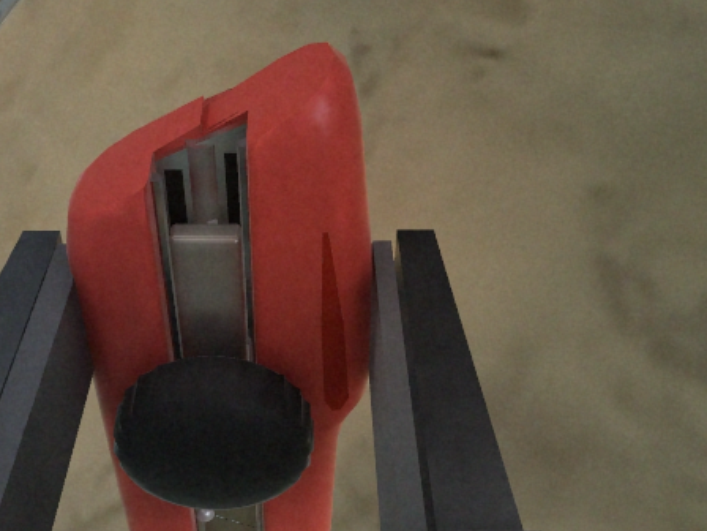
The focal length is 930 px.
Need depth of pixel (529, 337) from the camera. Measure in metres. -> roughly 0.347 m
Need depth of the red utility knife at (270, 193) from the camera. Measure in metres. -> roughly 0.086 m
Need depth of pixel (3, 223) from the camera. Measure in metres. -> roughly 0.512 m
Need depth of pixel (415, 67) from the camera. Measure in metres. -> roughly 0.413 m
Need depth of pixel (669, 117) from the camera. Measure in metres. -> roughly 0.350 m
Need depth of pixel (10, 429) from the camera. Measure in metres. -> roughly 0.078 m
